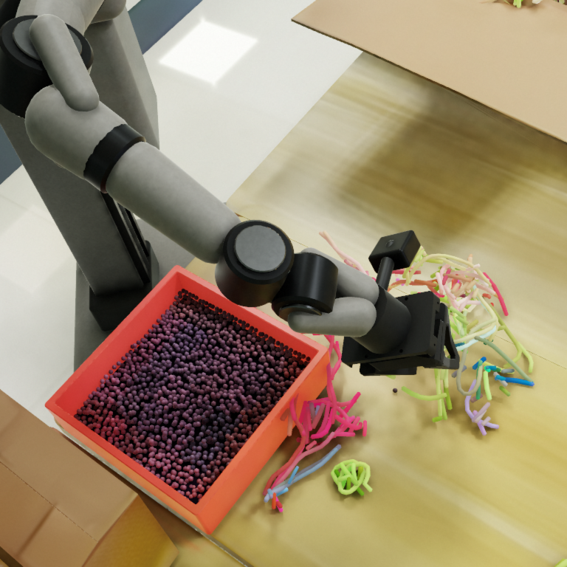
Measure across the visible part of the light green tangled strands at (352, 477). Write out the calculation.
True span ≈ 3.9 cm
Opposite edges: (333, 479), (369, 476)
Apparent span = sqrt((369 - 333)^2 + (479 - 476)^2) = 36 px
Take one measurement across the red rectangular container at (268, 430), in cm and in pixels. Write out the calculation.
True span ≈ 24.0 cm
Opposite edges: (116, 327), (275, 450)
Apparent span = sqrt((275 - 116)^2 + (450 - 327)^2) = 201 px
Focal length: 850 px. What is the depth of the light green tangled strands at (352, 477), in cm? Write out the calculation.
Depth = focal length * true span / apparent span = 850 * 3.9 / 36 = 92.1 cm
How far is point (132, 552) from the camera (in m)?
0.806
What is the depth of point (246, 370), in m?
0.974
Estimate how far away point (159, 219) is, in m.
0.756
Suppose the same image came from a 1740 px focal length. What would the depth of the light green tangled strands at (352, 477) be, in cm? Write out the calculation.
Depth = focal length * true span / apparent span = 1740 * 3.9 / 36 = 188.5 cm
